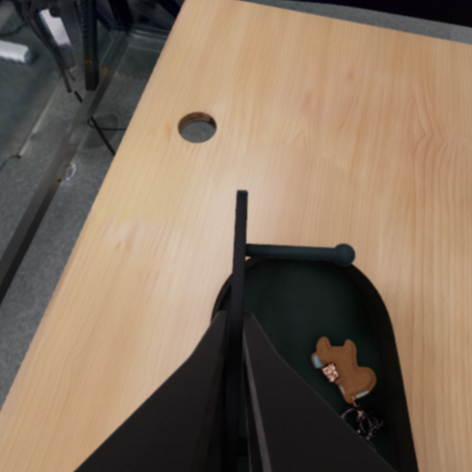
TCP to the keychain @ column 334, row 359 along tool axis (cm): 9.7
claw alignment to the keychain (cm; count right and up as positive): (8.5, -13.5)
